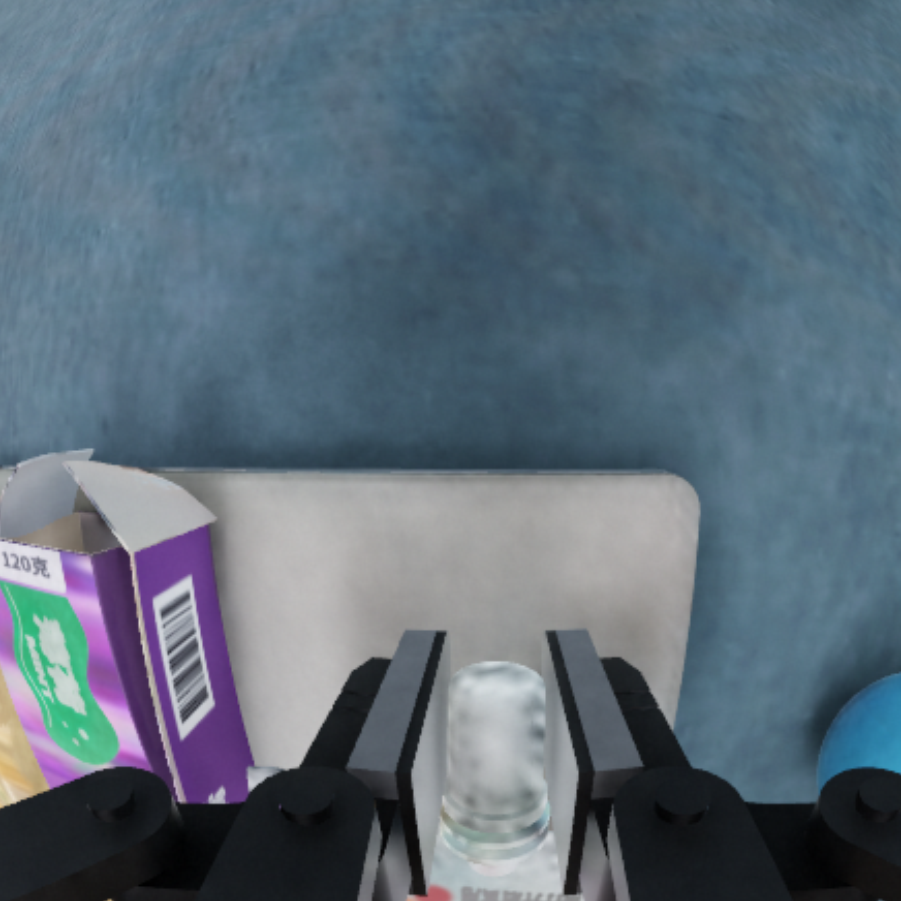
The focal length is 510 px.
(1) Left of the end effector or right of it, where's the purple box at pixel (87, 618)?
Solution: left
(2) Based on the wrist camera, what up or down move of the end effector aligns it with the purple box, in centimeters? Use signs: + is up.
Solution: +0.3
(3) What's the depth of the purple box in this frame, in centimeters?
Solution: 8.1
